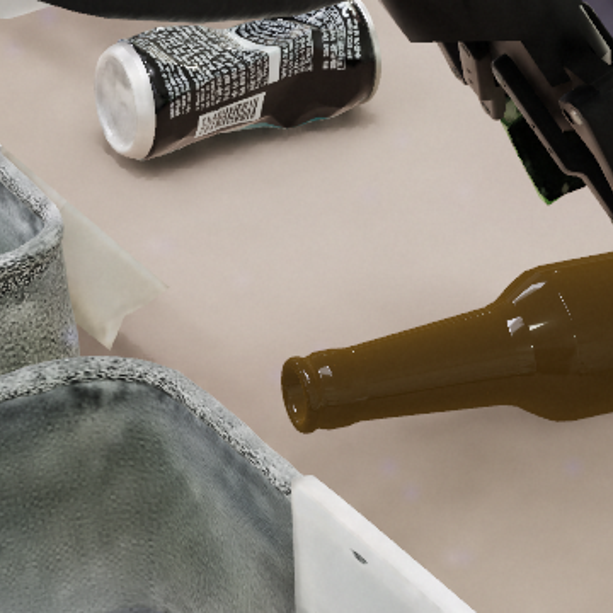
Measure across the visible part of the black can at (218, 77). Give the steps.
Physical size ≈ 12.2 cm
Opposite edges: (95, 105), (379, 43)
Apparent size = √((379 − 95)² + (105 − 43)²) = 291 px
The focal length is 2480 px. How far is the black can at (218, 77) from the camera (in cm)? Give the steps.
Distance = focal length × physical size ÷ apparent size = 2480 × 12.2 ÷ 291 = 104.0 cm
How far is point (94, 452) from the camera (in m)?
0.69
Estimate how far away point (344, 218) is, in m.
0.98
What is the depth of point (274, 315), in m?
0.91
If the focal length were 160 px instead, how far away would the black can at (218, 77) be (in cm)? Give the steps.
Distance = focal length × physical size ÷ apparent size = 160 × 12.2 ÷ 291 = 6.7 cm
